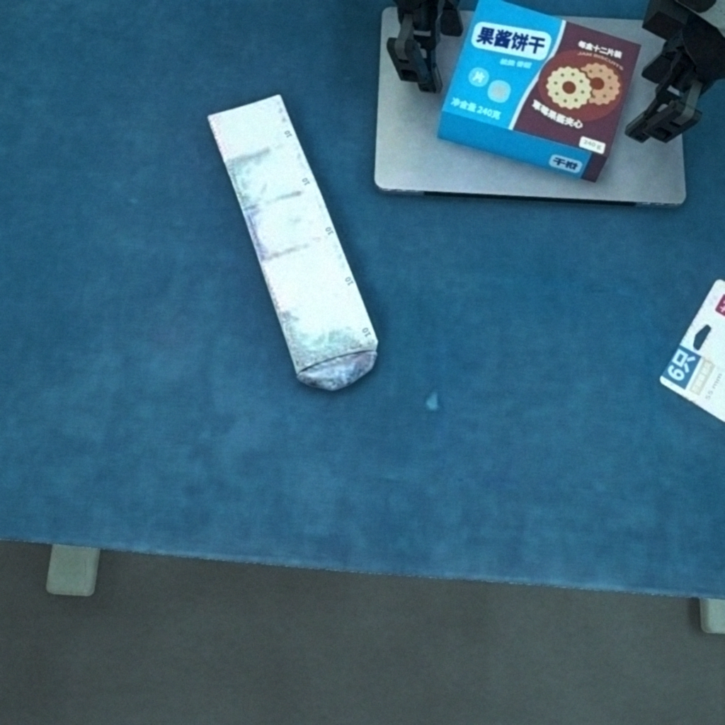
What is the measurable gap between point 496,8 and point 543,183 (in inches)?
7.03

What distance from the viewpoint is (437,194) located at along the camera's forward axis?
0.982 metres

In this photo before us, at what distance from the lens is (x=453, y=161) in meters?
0.986

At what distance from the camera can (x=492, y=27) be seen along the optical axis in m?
0.980

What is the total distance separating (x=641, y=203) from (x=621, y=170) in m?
0.037

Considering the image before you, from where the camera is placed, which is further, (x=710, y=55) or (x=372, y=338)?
(x=372, y=338)

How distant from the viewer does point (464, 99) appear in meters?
0.953

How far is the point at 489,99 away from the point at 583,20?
0.178 meters

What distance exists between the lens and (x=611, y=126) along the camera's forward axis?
3.108 feet

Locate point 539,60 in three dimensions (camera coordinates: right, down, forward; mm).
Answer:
(171, -291, 969)

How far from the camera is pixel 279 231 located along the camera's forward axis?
3.107 feet

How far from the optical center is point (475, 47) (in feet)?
3.189

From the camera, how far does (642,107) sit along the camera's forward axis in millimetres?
1012

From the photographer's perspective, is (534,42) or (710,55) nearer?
(710,55)

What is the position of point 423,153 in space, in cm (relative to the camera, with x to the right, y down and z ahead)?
(6.0, -20.6, 98.8)

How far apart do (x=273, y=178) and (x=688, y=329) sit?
42.0 cm

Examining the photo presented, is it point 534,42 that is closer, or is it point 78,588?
point 534,42

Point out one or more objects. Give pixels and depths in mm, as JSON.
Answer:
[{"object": "long white box", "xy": [263, 173], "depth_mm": 966}]
